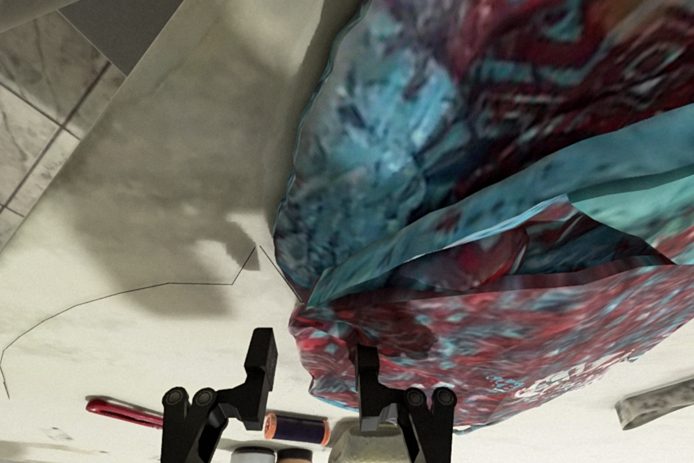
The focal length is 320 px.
nearest fingertip candidate the navy thread spool seen at 286,429 vs the red thread snips seen at 99,407 ... the navy thread spool
lateral gap from the gripper to the measuring tape seen at 678,397 ... right 11 inches
gripper advance to level with the measuring tape seen at 678,397 ... 2 inches
